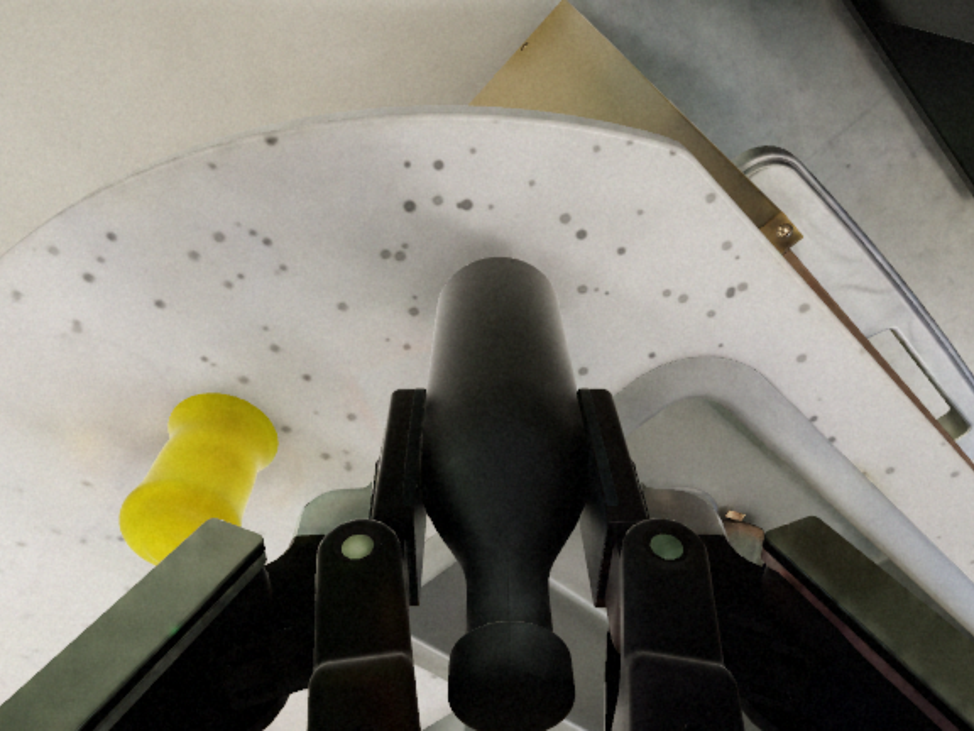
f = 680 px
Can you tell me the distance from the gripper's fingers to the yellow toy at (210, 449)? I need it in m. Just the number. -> 0.098
